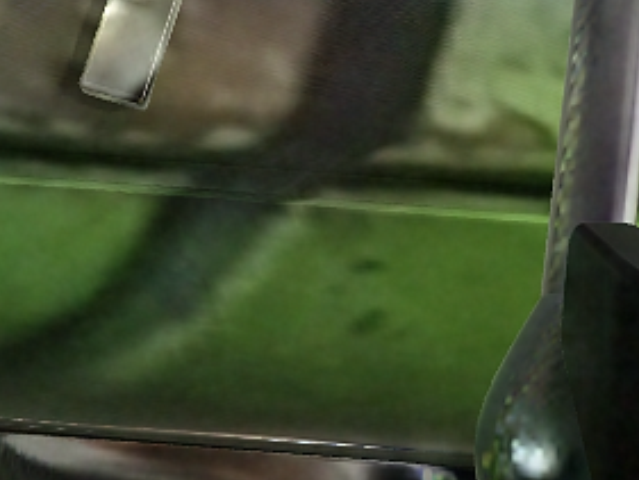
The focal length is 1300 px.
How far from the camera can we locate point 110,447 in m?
0.340

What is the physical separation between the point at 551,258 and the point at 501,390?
0.025 m

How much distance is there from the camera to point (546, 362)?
20.8 centimetres

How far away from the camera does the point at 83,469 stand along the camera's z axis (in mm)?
342

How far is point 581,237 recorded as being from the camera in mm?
92

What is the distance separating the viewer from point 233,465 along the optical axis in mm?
335

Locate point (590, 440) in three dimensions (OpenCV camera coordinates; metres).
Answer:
(0.019, 0.014, 0.091)

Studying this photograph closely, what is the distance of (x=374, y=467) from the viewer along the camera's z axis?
1.136ft

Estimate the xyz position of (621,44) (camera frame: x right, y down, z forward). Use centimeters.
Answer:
(5.3, -3.4, 22.6)

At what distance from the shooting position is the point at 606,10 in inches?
8.97

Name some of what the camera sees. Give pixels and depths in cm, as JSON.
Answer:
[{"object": "small shiny metal block", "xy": [148, 12], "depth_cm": 25.9}]

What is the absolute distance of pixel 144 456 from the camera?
0.337m
